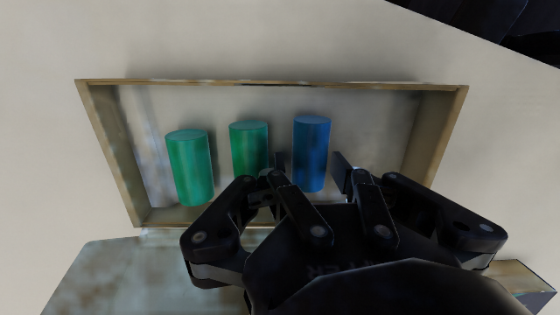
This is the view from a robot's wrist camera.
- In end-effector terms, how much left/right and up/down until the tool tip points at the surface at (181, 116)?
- Left by 11 centimetres / up by 4 centimetres.
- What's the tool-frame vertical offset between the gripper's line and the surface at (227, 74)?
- Up by 7 centimetres.
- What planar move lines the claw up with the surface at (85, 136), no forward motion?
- Left by 21 centimetres / up by 2 centimetres.
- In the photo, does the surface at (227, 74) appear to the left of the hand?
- Yes.
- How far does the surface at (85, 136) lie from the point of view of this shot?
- 18 centimetres.
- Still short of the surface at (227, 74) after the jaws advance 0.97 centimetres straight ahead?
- Yes.
